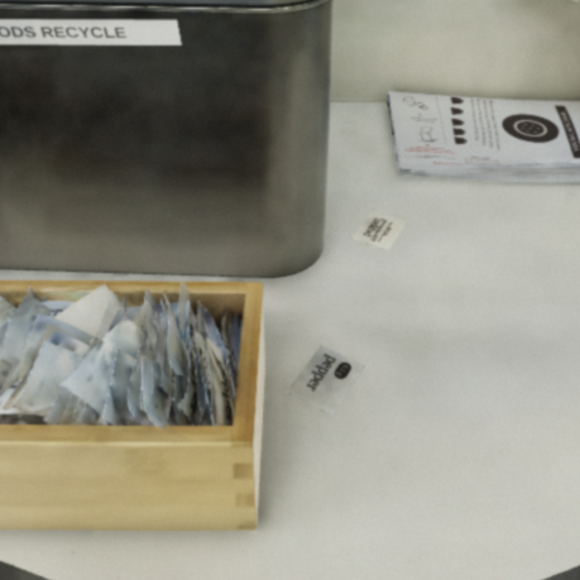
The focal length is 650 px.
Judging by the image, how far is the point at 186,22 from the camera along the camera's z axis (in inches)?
11.59

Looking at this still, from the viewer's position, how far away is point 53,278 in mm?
401

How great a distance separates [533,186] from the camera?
0.479 meters

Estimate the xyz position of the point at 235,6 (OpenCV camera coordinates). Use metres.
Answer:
(-0.025, -0.131, 0.288)

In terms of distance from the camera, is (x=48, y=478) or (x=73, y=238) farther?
(x=73, y=238)

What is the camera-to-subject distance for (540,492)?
29.5cm

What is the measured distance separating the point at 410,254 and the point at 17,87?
0.251 meters

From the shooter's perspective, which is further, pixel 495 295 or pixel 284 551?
pixel 495 295

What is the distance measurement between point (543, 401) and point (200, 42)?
246 mm

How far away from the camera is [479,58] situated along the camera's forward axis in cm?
55.2

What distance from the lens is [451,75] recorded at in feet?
1.848

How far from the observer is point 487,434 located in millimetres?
318

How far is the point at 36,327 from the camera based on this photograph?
0.899 feet

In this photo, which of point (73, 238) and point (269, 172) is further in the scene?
point (73, 238)

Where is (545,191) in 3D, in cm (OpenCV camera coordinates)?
(18.9, -7.4, 47.4)

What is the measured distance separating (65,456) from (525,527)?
0.190 m

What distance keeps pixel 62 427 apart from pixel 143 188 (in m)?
0.157

